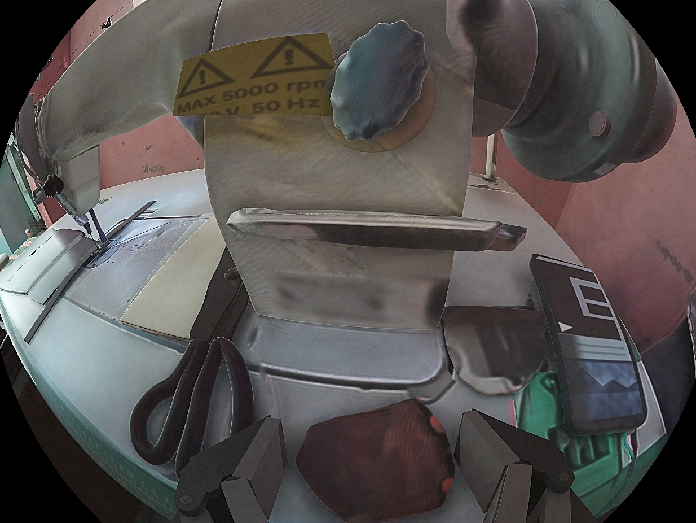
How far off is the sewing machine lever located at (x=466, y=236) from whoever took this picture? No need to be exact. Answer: 0.08 m
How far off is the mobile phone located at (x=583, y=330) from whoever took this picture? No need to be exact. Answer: 0.12 m
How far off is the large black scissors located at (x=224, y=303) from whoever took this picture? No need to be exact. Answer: 0.15 m
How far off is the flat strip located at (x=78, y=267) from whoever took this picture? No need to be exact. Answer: 0.19 m
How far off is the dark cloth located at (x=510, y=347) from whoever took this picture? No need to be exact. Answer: 0.13 m
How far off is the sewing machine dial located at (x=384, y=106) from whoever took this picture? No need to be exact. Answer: 0.05 m
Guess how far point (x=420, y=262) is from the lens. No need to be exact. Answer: 0.12 m
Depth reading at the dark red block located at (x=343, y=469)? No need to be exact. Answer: 0.08 m
